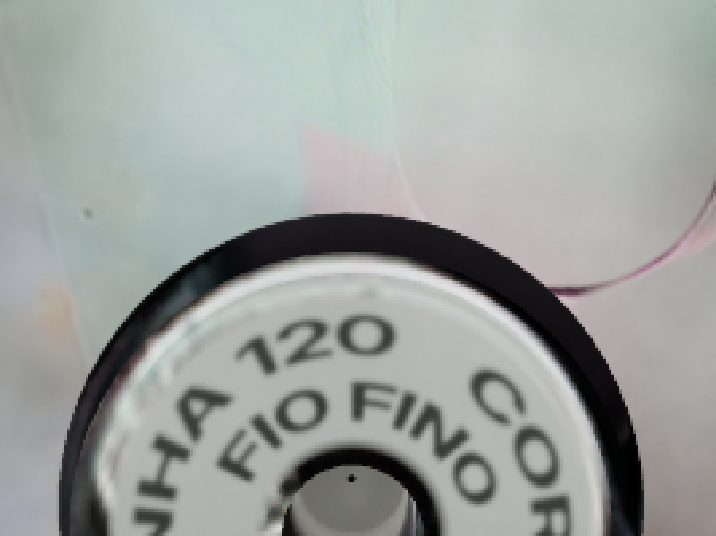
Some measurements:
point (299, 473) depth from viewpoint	6.0 centimeters
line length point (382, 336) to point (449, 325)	0.4 centimeters
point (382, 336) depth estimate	6.1 centimeters
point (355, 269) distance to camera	6.1 centimeters
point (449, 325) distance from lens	6.1 centimeters
